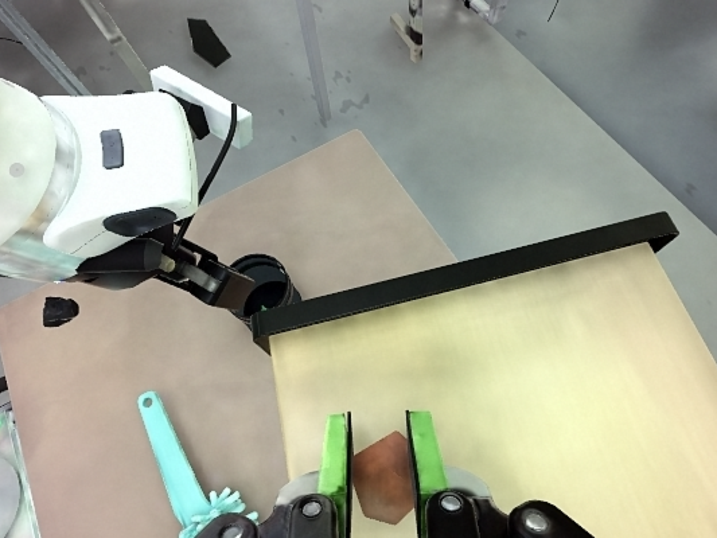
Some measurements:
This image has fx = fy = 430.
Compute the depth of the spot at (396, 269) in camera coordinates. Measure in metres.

I'd say 0.592 m.

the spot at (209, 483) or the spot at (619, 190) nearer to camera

Looks like the spot at (209, 483).

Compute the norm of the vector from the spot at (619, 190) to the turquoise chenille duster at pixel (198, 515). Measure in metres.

approx 1.685 m

